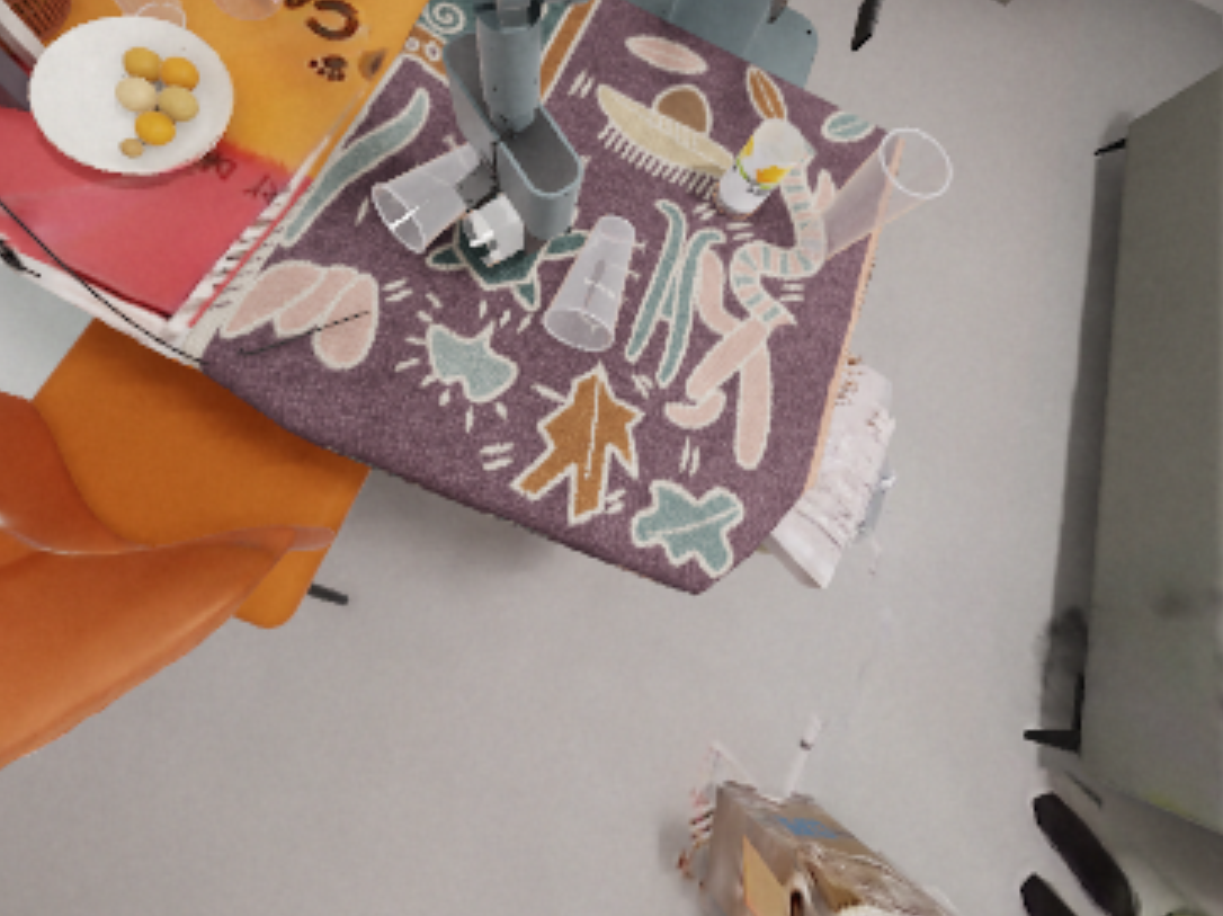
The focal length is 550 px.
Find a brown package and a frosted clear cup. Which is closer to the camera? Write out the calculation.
Brown package: at (775, 873), depth: about 94.2 cm
Frosted clear cup: at (603, 272), depth: about 57.7 cm
Depths: 57.7 < 94.2
Closer to the camera: frosted clear cup
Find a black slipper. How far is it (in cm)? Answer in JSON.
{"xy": [1042, 910], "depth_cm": 119.4}
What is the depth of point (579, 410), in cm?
60.0
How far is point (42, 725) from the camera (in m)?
0.381
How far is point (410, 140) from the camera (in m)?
0.649
